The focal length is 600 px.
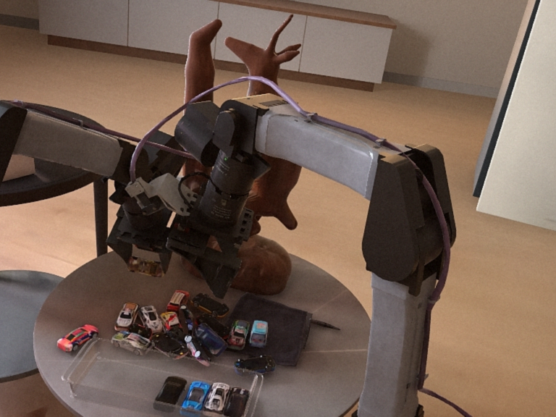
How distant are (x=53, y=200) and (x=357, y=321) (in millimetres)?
1482

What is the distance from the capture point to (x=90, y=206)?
2221 millimetres

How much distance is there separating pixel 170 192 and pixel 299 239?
4.620ft

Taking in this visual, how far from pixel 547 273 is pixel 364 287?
0.77 meters

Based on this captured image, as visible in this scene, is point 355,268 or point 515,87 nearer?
point 355,268

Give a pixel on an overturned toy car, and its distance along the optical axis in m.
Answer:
(216, 310), 1.080 m

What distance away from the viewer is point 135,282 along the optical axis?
1.16 metres

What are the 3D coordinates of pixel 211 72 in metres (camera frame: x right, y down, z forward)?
(-0.117, -0.237, 1.049)

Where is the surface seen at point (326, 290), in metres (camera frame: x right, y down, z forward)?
(0.098, 0.167, 1.213)

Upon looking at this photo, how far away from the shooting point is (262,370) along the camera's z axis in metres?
0.95

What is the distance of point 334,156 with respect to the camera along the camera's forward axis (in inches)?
25.40

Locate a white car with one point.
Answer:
(147, 313)

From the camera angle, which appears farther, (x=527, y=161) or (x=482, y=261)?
(x=527, y=161)

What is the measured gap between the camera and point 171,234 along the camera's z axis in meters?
0.79

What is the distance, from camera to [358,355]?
104.3 centimetres

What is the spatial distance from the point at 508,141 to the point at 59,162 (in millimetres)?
2129

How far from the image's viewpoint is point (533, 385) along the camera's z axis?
162.7cm

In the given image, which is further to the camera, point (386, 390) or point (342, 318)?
point (342, 318)

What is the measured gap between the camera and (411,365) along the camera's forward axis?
26.00 inches
